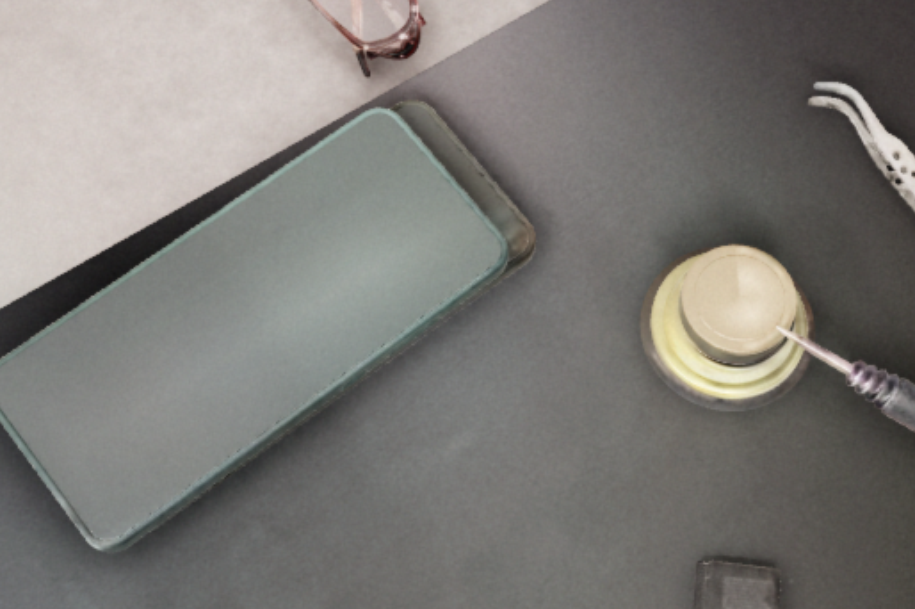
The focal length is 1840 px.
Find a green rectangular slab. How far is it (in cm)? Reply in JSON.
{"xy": [283, 328], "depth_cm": 63.4}
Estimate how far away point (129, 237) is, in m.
0.67
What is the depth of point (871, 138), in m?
0.69
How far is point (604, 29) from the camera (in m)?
0.71
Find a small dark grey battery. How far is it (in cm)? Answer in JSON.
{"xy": [755, 600], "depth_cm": 61.9}
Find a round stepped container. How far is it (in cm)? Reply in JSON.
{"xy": [739, 367], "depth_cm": 63.8}
